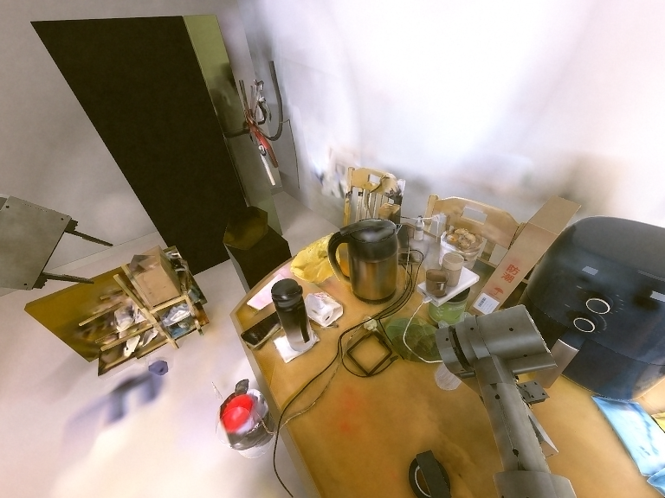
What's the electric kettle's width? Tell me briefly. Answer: The real-world width of the electric kettle is close to 20.7 centimeters.
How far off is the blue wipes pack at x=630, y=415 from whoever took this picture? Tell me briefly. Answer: Looking through the camera, the blue wipes pack at x=630, y=415 is about 49.4 centimeters away.
